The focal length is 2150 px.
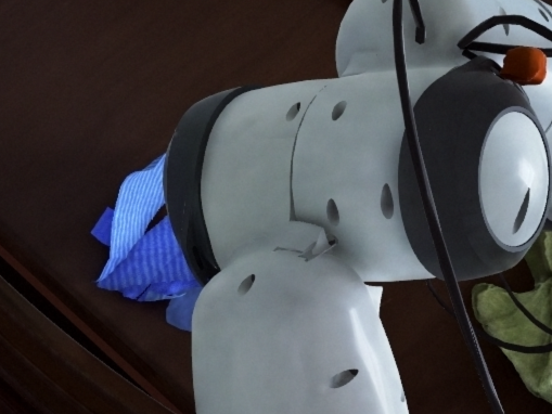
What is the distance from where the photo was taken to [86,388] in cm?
162.1

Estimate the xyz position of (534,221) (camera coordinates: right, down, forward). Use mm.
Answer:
(132, 7, 1101)

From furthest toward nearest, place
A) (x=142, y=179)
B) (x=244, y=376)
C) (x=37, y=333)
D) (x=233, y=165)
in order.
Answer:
1. (x=142, y=179)
2. (x=37, y=333)
3. (x=233, y=165)
4. (x=244, y=376)

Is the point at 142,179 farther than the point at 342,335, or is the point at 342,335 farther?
the point at 142,179

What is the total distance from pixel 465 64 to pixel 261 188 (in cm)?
12.4

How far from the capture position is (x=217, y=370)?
1.077 meters

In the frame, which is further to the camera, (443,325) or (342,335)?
(443,325)

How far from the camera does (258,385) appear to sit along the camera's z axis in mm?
1065

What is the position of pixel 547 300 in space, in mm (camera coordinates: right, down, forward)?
(220, 76, 1748)

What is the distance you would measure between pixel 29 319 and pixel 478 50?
0.468 m

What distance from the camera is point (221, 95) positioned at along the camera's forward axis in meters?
1.177

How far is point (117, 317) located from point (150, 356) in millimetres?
42

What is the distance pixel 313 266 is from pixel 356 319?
0.034 metres

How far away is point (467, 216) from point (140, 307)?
2.279 ft

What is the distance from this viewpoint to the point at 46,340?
1.490 m

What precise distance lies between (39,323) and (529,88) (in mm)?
446

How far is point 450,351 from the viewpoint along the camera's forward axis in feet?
5.818

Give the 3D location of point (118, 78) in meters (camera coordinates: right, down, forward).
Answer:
(-0.134, -0.110, 1.827)

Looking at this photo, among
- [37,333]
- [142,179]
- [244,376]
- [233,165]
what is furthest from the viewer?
[142,179]

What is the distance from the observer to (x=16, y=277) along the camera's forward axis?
6.706 feet

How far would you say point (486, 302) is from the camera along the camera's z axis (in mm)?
1771

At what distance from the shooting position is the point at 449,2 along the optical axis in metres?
1.172

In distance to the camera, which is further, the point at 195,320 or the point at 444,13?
the point at 444,13
